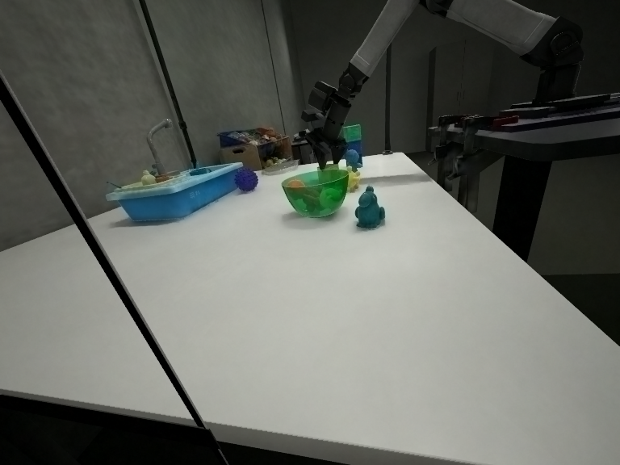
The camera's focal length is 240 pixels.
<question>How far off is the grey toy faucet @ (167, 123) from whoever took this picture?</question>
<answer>~87.1 cm.</answer>
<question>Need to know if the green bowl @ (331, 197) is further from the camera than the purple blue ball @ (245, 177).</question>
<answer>No.</answer>
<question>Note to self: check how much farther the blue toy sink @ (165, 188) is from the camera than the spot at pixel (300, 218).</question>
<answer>~9.4 cm.</answer>
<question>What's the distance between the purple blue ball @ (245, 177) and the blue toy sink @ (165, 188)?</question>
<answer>~27.2 cm.</answer>
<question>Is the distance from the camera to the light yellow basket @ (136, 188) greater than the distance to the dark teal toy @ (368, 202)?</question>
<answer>Yes.</answer>
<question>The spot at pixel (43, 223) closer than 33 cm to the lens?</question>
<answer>No.</answer>
